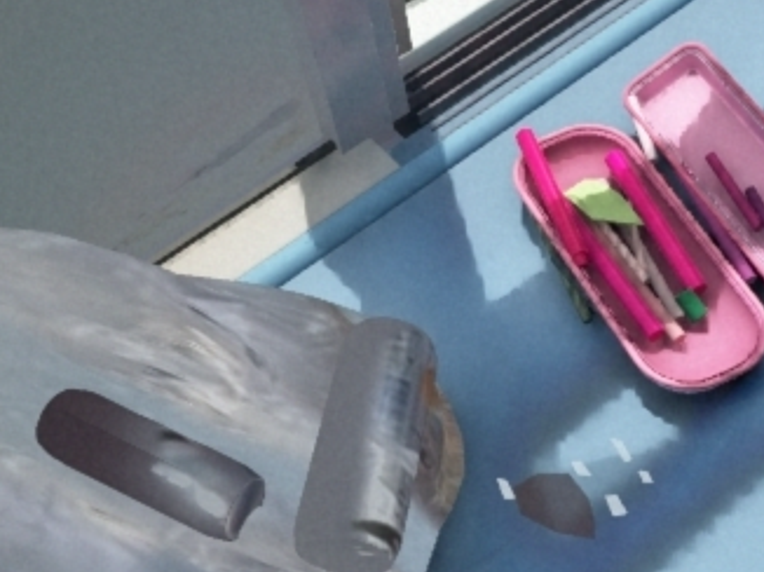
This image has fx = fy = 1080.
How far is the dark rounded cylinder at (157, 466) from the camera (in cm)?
58.7
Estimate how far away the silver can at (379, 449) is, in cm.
59.2
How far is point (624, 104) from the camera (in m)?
0.815
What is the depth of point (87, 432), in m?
0.581
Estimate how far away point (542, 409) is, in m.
0.722
